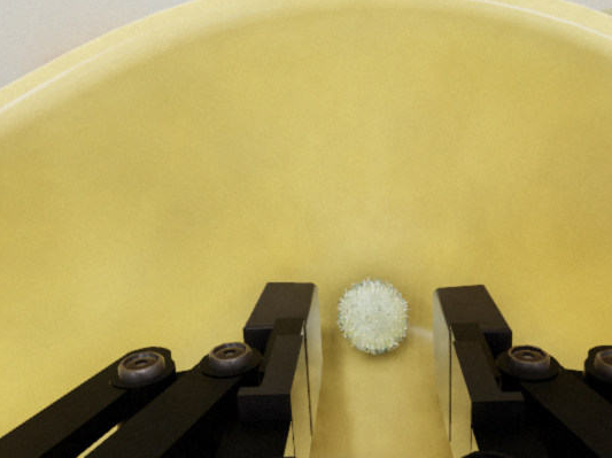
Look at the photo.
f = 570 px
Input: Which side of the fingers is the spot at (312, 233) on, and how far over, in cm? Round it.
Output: left: 1 centimeter
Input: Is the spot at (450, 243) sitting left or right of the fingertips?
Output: right
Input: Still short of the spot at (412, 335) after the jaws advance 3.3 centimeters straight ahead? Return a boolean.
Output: false
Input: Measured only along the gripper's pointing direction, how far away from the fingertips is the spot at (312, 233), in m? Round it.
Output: 0.01 meters
